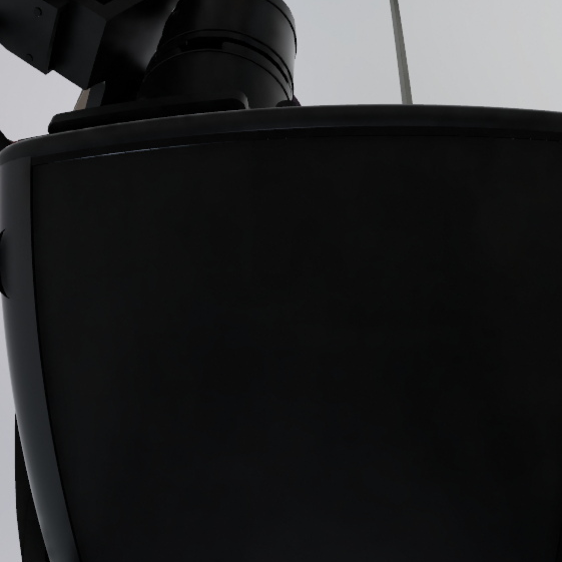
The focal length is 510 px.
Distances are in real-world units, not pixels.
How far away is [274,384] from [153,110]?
0.080m

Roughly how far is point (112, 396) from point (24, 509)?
0.105ft

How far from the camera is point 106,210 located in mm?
56

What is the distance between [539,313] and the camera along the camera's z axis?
0.166ft

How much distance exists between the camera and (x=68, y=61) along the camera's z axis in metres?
0.174

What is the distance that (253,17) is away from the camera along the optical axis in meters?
0.174

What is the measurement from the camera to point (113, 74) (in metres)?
0.196

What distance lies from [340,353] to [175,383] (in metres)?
0.019

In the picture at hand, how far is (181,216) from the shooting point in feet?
0.179

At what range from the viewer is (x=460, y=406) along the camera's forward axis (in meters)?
0.052

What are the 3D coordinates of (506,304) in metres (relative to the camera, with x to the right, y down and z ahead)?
(0.024, 0.002, 0.051)

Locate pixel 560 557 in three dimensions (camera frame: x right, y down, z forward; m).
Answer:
(0.035, 0.035, 0.051)

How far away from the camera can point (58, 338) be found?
0.057m

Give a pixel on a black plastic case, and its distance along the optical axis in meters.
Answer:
(225, 312), 0.055 meters
